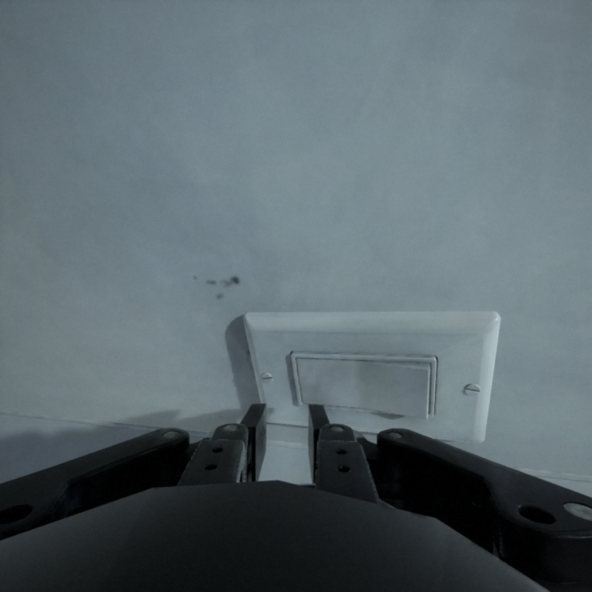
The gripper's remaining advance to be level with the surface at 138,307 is 23 millimeters.
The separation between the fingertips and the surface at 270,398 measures 25 millimeters.
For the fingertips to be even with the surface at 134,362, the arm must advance 46 millimeters.
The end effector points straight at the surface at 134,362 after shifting 96 millimeters left and 24 millimeters up.
